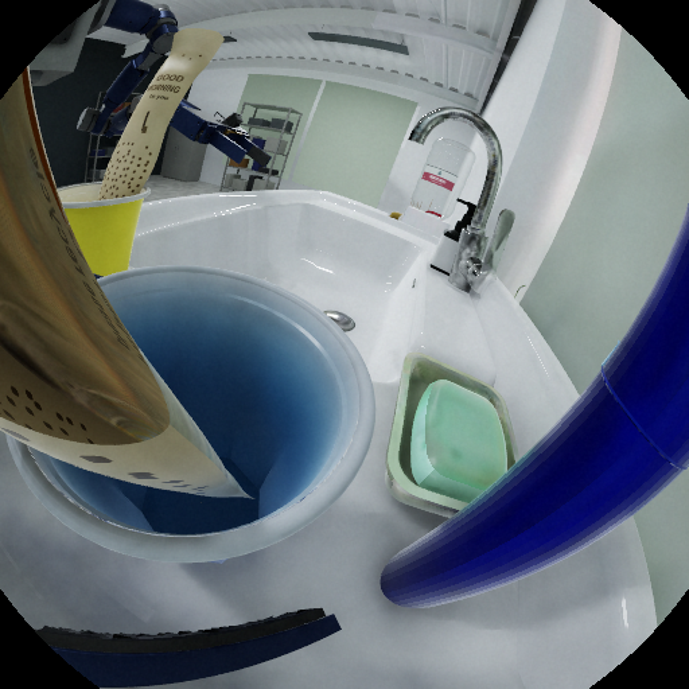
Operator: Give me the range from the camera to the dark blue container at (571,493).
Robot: It's roughly 3.6 centimeters from the lens.
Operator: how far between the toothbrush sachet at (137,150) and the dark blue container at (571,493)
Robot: ~24.7 centimeters
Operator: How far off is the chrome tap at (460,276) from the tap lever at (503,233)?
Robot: roughly 11.2 centimeters
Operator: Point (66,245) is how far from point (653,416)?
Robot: Straight line: 6.8 centimeters.
